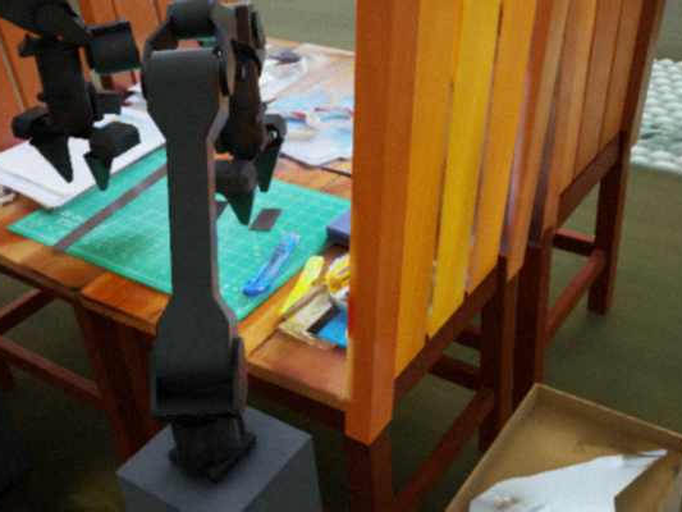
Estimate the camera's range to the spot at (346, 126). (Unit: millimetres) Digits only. 1427
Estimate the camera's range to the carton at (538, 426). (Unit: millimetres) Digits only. 1049
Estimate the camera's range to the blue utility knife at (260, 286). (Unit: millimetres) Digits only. 1067
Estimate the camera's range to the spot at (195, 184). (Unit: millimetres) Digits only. 800
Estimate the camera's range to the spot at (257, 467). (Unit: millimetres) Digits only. 839
